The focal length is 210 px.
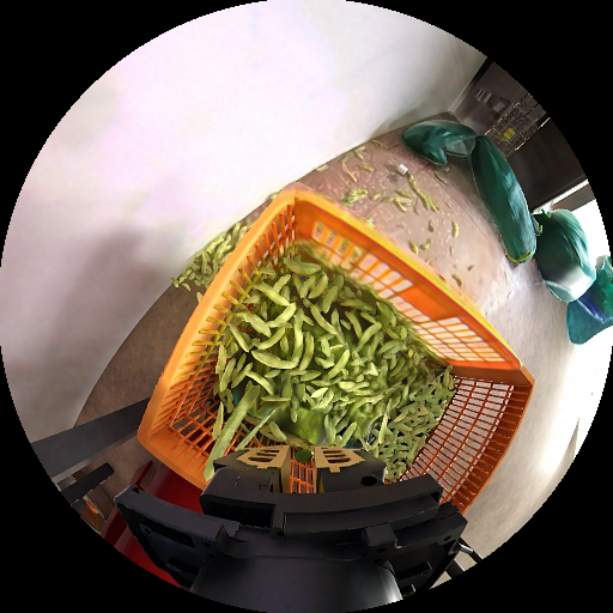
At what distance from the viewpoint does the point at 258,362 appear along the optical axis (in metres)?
0.311

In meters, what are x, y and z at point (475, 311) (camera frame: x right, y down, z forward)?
(0.213, 0.007, 0.208)

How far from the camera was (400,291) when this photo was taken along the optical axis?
26.9 centimetres

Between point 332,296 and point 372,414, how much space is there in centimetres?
23.3

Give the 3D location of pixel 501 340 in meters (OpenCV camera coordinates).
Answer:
(0.274, 0.048, 0.208)

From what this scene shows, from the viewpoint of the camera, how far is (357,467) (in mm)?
61

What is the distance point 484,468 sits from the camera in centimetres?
20.1

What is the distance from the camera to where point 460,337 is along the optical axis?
264mm

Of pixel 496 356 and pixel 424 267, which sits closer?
pixel 424 267

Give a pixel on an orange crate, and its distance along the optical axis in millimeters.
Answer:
[459,340], 274 millimeters

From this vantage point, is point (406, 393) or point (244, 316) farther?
point (406, 393)

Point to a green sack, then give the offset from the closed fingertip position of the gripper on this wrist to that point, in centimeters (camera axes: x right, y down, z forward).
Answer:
(539, 258), offset (102.9, -31.1, 39.4)

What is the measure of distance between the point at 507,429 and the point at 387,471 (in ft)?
0.837

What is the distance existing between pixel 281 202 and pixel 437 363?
455 millimetres

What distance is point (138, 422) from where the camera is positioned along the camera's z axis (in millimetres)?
232

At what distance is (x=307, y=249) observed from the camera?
320 millimetres

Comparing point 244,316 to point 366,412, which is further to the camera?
point 366,412

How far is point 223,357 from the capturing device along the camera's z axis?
249 millimetres

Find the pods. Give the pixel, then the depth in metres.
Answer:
[372, 381], 0.325 metres

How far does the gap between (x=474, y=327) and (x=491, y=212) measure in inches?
25.76
